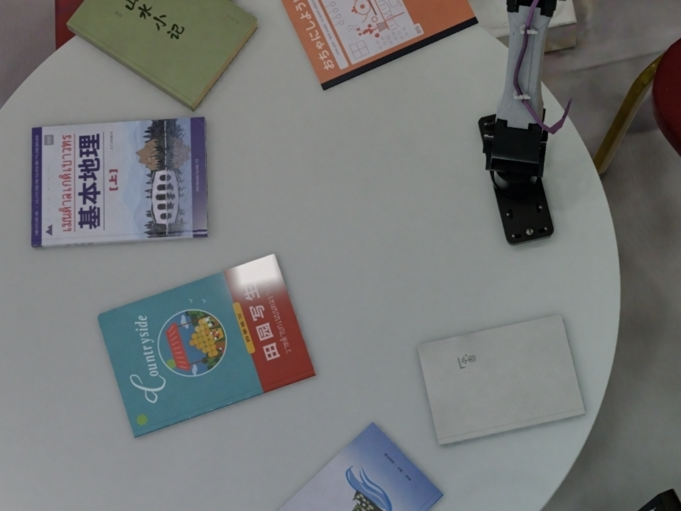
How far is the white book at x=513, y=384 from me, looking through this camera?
Depth: 2.87 m.
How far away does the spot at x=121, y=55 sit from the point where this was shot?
3.04 m from the camera.
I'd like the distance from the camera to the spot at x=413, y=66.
Close to 3.03 m.
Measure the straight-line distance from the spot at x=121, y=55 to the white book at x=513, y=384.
They're about 0.77 m apart.
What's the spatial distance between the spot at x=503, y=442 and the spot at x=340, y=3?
That's roughly 0.71 m.
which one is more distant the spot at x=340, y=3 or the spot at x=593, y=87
The spot at x=593, y=87 is deeper.
